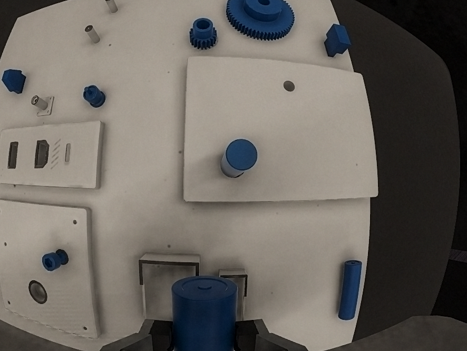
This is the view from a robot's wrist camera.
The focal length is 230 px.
Prompt: How far ahead of your fingertips is the wide blue plug at x=339, y=46, counting only the way the gripper faces?
Response: 28 mm ahead.

Prompt: Going 50 mm along the direction the fingers point: short of the small blue block at x=13, y=78 still?
Response: No

Prompt: pointing at the wide blue plug at x=339, y=46: required horizontal and vertical move
Response: Just 114 mm right and 194 mm up.

Prompt: In the image from the wrist camera, what shift lines the gripper up on the small blue peg at x=55, y=263?
Response: 103 mm left and 24 mm up, then it's aligned.

Prompt: How far in the gripper's pointing direction does the large blue disc gear at x=273, y=23 lie beyond the fingertips?
Response: Close to 40 mm.

Prompt: Please state the horizontal and vertical adjustment that aligns the gripper's axis with the small blue block at x=13, y=78.
Response: 179 mm left and 176 mm up.

Prompt: The large blue disc gear at x=273, y=23: left or right of the hand?
Response: My answer: right.

Prompt: How should I move — left/right, up/down — so the gripper aims at the thin blue battery cylinder at x=352, y=274?
Response: That's 114 mm right and 10 mm up.

